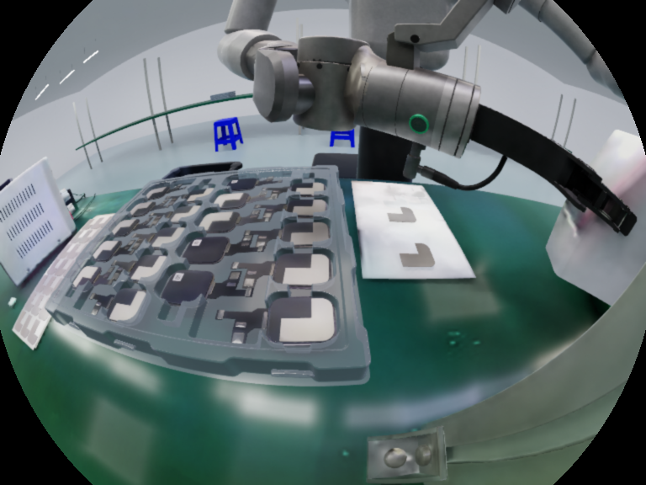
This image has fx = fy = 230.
The vector from the watch display seen at [313, 322] to the white power supply seen at [65, 222] has a length of 45.6 centimetres.
Straight-line distance, the point at [341, 471] to the white backing sheet seen at [383, 260]: 17.0 centimetres.
Weighing the white power supply seen at [65, 222] against the watch display seen at [313, 322] for camera distance, the nearer is the watch display.
The depth at the point at [325, 61] is 12.8 centimetres.
Seen from the camera, the white backing sheet seen at [383, 260] lies at a depth of 20.4 centimetres.
The estimated depth of the point at [315, 330] from the camera is 13.8 centimetres.
The picture puts the point at [243, 322] at a depth of 14.1 centimetres.
The distance from the camera to the point at [420, 144] is 15.0 centimetres.
